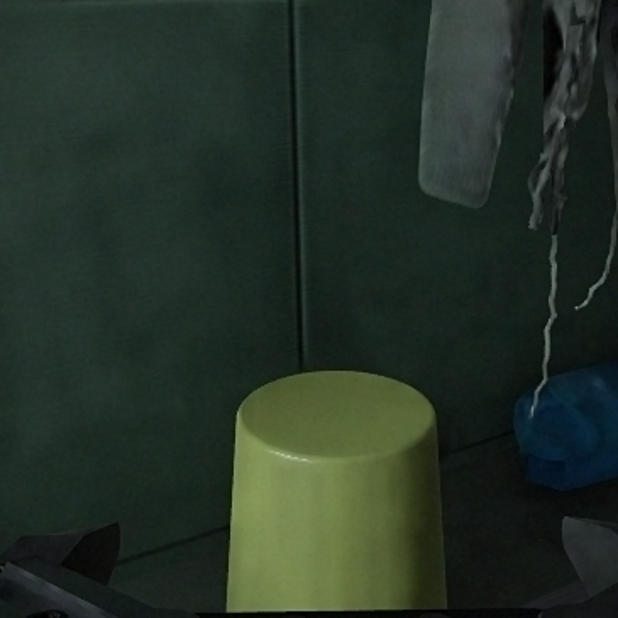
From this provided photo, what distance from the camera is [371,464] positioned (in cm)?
27.7

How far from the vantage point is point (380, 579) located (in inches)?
11.36

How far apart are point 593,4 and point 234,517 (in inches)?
8.03

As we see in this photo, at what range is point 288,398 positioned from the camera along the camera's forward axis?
31.4 cm

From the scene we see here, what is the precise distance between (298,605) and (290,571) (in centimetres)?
1.2

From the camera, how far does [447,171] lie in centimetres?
31.9

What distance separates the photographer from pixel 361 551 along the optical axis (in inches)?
11.19

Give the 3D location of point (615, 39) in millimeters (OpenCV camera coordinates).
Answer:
(105, -92, 319)

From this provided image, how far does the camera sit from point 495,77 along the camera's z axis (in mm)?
312

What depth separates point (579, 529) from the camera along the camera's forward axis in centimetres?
19.9

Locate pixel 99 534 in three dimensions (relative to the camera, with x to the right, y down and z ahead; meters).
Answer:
(-0.043, 0.046, 0.191)

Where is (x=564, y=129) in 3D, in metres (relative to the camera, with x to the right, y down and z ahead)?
(0.087, -0.061, 0.317)

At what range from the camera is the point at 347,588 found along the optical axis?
0.287m

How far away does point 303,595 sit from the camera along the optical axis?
28.9 cm
